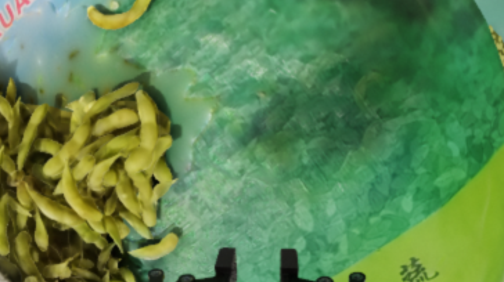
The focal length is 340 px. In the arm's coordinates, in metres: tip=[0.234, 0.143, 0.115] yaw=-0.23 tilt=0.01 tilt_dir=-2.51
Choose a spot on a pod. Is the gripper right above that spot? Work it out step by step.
Pod: pixel (101, 21)
Going straight down, the gripper lands at: (263, 202)
Error right in the image ≈ -0.113 m
Error up in the image ≈ 0.129 m
Image right, in the arm's axes = (cos(yaw), sin(yaw)) = (cos(-0.23), sin(-0.23)) = (0.974, -0.228)
Image up, in the arm's axes = (-sin(yaw), cos(yaw)) = (0.228, 0.974)
Move = error right × image right + error up × image up = -0.113 × (0.974, -0.228) + 0.129 × (0.228, 0.974) = (-0.081, 0.151) m
Target = tip + move = (0.234, 0.143) + (-0.081, 0.151) = (0.153, 0.294) m
Length of the move = √((-0.081)² + 0.151²) = 0.171 m
Lined up (within 0.02 m)? 0.171 ≥ 0.02, so no
